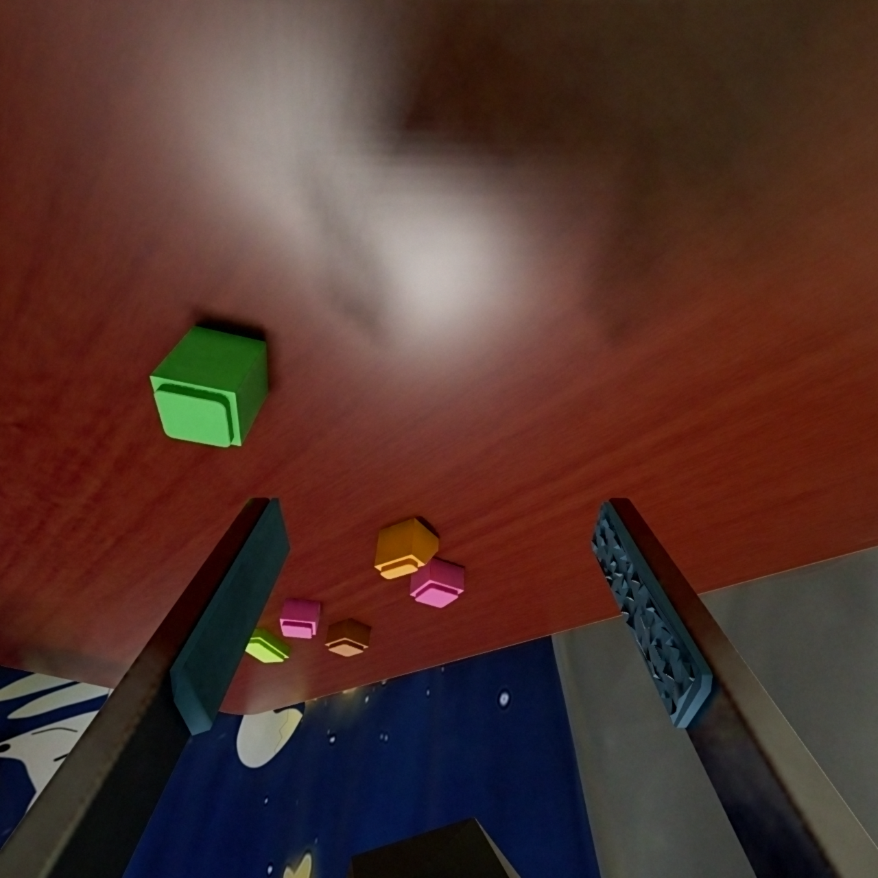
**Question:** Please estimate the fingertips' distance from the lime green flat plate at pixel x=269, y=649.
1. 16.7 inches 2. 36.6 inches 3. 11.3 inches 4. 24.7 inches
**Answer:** 1. 16.7 inches

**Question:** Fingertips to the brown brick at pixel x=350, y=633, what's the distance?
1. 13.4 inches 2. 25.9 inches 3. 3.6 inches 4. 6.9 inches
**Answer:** 1. 13.4 inches

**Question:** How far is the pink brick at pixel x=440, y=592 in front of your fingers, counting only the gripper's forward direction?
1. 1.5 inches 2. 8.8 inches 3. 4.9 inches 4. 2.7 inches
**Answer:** 3. 4.9 inches

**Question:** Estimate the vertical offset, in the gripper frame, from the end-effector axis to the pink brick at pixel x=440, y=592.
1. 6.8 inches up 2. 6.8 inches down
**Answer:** 2. 6.8 inches down

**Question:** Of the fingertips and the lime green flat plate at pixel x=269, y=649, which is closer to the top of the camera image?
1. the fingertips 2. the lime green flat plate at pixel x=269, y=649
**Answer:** 1. the fingertips

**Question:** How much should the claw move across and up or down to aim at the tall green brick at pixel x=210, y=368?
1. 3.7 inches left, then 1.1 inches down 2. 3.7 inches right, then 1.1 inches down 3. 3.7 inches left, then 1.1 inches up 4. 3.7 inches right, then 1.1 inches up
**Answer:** 3. 3.7 inches left, then 1.1 inches up

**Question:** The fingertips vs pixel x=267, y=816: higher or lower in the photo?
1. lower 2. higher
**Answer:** 2. higher

